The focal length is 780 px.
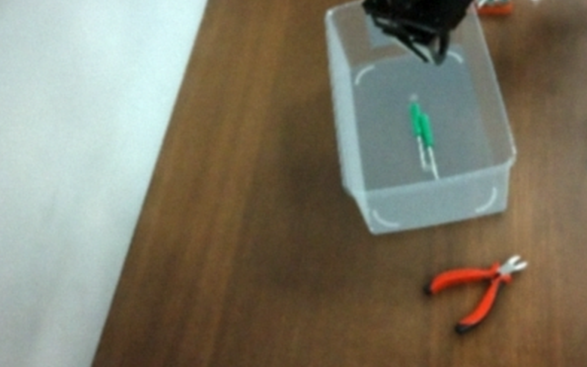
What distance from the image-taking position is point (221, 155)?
1052mm

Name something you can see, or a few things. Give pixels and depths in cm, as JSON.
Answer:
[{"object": "clear plastic container", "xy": [359, 58], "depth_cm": 108.0}, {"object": "red handled pliers", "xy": [505, 269], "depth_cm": 83.5}]

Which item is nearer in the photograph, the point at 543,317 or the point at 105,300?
the point at 543,317

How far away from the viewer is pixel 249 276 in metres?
0.92

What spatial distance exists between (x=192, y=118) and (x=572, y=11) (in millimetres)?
541

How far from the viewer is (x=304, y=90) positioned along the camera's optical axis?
3.567 ft

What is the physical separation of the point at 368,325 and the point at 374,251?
0.310 ft

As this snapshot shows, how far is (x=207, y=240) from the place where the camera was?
38.20 inches

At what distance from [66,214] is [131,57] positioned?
254 millimetres

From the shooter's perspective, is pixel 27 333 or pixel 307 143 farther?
pixel 307 143

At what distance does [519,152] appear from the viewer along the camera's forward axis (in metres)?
0.93

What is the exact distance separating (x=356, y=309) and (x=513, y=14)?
489mm

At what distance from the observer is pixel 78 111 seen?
891 millimetres

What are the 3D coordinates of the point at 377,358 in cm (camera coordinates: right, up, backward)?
(8.8, -18.4, -82.1)

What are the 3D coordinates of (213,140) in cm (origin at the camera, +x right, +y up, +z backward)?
(-11.0, 5.8, -107.2)

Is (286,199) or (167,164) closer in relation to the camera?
(286,199)

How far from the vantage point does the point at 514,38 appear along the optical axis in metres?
1.05

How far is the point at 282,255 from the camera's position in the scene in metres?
0.93
